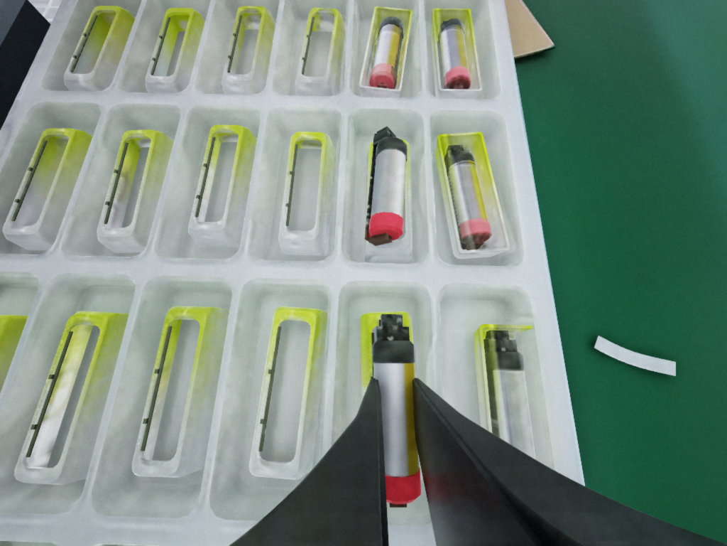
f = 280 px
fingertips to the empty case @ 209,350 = 0.091 m
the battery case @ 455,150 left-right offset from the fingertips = 0.045 m to the right
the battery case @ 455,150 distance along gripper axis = 0.120 m
